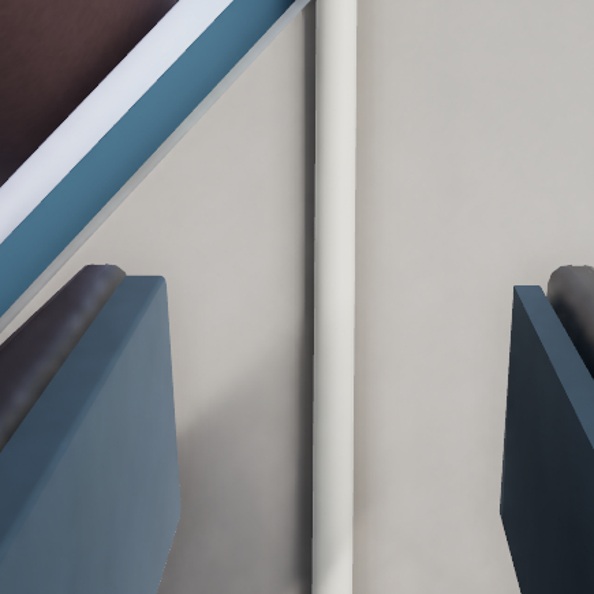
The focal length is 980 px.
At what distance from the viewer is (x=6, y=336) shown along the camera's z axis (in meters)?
0.12

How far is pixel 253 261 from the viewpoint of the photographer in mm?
117

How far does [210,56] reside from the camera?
0.12m

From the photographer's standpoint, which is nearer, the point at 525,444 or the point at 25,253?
the point at 525,444

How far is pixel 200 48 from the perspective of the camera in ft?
0.41

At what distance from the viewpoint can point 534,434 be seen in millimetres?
66

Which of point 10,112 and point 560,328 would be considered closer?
point 560,328

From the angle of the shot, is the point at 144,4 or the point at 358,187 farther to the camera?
the point at 144,4

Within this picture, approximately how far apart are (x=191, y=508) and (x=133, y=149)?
0.04 m

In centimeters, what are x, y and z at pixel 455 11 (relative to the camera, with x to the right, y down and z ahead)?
(1.9, -3.5, 11.8)

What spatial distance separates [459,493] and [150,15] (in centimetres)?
43.6

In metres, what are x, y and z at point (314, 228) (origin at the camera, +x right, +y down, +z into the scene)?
(0.002, -0.008, 0.117)

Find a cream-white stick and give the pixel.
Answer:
(337, 362)

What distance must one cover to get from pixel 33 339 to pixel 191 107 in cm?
6.8

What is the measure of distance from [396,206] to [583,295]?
0.05 meters

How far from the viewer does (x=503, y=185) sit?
0.382ft

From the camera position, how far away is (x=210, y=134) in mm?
119

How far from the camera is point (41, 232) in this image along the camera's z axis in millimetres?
124
